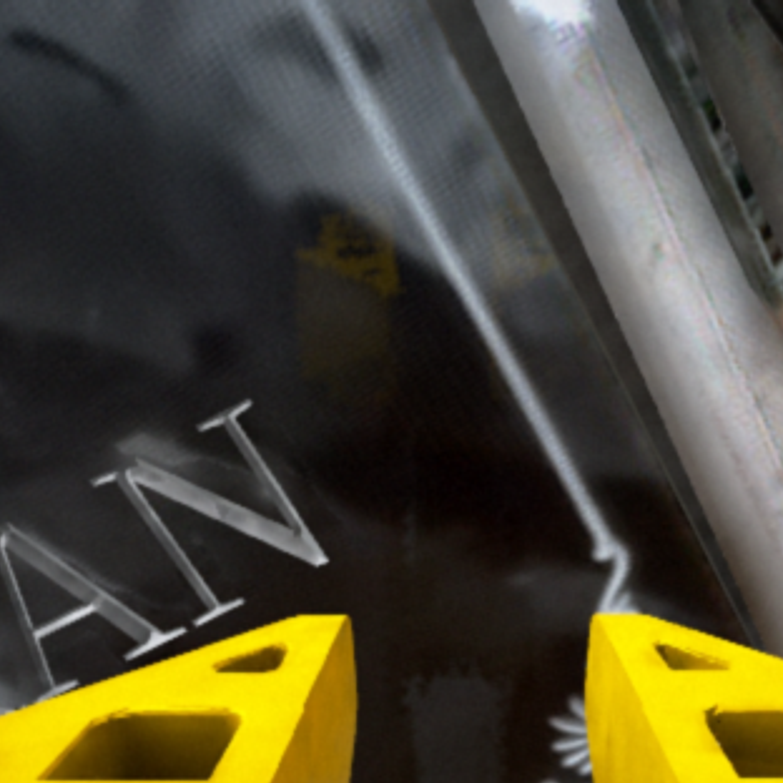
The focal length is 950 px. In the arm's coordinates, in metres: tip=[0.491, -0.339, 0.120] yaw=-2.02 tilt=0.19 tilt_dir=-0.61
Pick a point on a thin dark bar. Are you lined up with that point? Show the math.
Thin dark bar: pixel (651, 23)
Where the gripper would land: (455, 419)
Gap right in the image: about 0.032 m
Gap up in the image: about 0.062 m
Image right, in the arm's axes = (cos(yaw), sin(yaw)) = (cos(-2.02), sin(-2.02)) = (-0.434, -0.901)
Image up, in the arm's axes = (-sin(yaw), cos(yaw)) = (0.901, -0.434)
Move = gap right * image right + gap up * image up = 0.032 * (-0.434, -0.901) + 0.062 * (0.901, -0.434) = (0.042, -0.056) m
New position = tip + move = (0.491, -0.339) + (0.042, -0.056) = (0.533, -0.395) m
Distance to move = sqrt(0.042^2 + (-0.056)^2) = 0.070 m
Lined up (within 0.02 m)? 0.070 >= 0.02, so no
